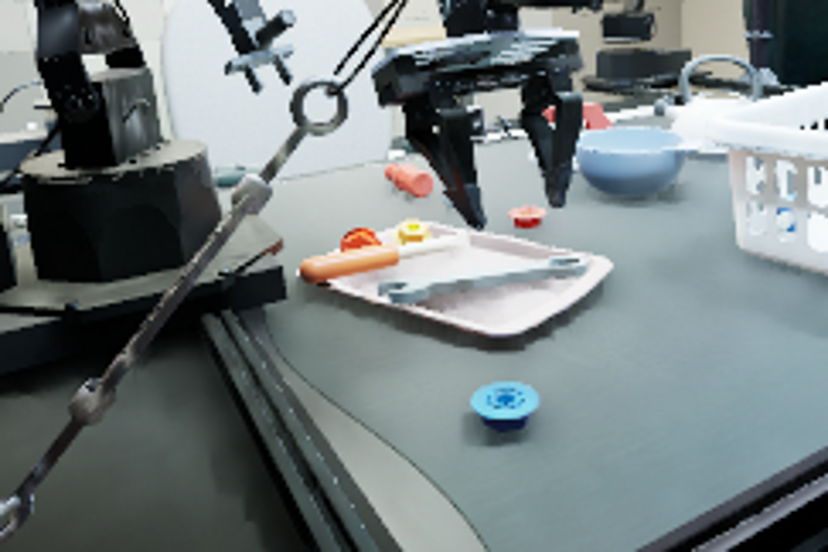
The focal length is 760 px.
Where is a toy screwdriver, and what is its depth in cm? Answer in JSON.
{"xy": [390, 257], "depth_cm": 60.3}
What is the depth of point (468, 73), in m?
0.484
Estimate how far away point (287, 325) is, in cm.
53.7
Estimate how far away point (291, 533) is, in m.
0.335
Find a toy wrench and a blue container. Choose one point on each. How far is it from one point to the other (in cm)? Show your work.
Toy wrench: at (407, 294), depth ~ 52.6 cm
Blue container: at (659, 161), depth ~ 76.0 cm
Gap across the image ~ 24.8 cm
Depth gap = 76.0 - 52.6 = 23.4 cm
Distance = sqrt(gap across the image**2 + depth gap**2) = sqrt(24.8**2 + 23.4**2) = 34.1 cm
